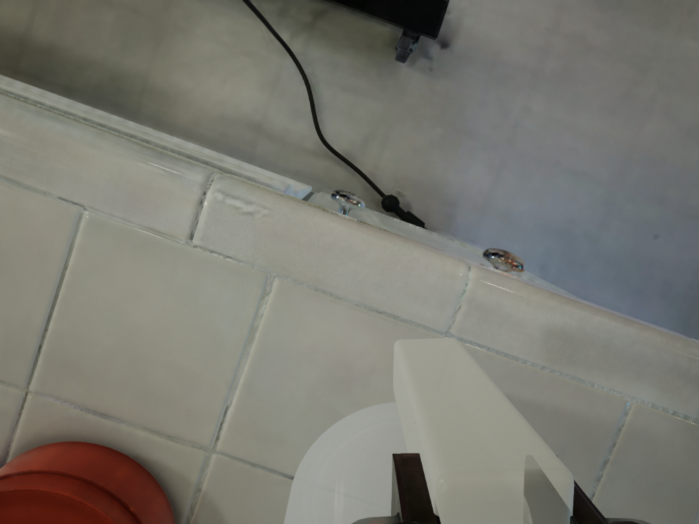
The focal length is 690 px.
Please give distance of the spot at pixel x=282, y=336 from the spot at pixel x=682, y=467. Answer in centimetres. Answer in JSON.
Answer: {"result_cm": 25.1}
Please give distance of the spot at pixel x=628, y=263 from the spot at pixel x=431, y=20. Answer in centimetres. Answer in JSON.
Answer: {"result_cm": 59.4}
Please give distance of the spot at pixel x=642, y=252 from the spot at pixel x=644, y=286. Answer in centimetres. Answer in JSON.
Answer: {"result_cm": 6.7}
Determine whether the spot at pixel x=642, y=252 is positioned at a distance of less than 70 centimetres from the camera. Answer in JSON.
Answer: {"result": false}
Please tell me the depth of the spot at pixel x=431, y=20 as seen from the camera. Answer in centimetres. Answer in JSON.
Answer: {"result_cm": 117.4}
